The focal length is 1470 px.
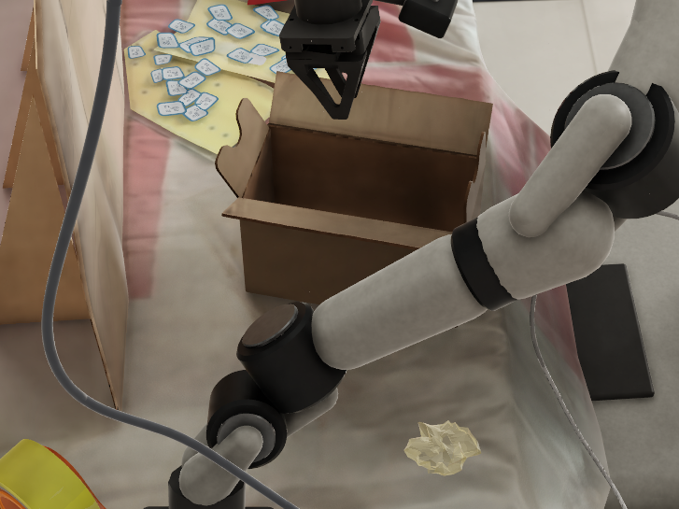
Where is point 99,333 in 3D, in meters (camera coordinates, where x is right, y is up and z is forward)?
(-0.206, -0.068, 1.281)

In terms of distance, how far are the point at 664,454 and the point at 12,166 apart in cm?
78.2

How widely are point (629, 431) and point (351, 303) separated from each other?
74.2cm

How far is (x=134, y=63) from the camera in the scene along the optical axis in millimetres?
1677

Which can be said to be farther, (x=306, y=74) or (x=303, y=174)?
(x=303, y=174)

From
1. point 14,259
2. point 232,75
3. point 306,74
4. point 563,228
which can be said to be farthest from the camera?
point 232,75

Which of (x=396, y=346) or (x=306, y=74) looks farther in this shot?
(x=306, y=74)

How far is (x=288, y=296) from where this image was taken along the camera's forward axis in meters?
1.45

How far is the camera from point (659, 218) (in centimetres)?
188.3

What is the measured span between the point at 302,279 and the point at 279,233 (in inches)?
2.65

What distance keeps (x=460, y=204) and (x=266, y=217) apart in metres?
0.22

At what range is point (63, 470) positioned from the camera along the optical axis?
4.007 ft

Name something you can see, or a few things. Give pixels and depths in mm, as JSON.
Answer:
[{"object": "grey cable", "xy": [135, 421], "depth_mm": 951}, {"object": "yellow sticker sheet", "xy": [233, 36], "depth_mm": 1699}]

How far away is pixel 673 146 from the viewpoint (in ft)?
3.14

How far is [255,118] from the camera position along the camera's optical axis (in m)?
1.40

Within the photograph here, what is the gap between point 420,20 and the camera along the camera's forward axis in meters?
1.22

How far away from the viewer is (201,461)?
1.08 metres

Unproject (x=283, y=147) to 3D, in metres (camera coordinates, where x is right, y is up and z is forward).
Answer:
(-0.054, 0.104, 1.431)
